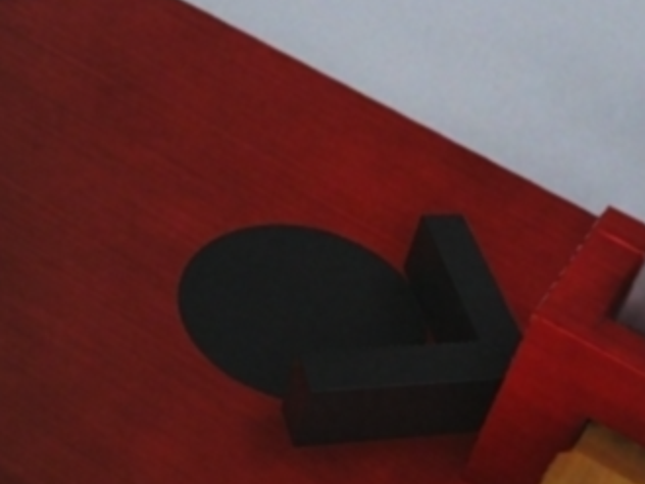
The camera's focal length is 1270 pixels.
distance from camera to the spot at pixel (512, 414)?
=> Close to 17.0 cm.
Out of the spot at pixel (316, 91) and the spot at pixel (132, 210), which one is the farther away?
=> The spot at pixel (316, 91) is deeper.
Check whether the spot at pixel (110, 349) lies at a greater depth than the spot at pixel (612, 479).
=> Yep.
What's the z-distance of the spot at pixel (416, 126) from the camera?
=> Close to 24.6 cm.
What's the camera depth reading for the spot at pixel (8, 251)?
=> It's 19.8 cm away.
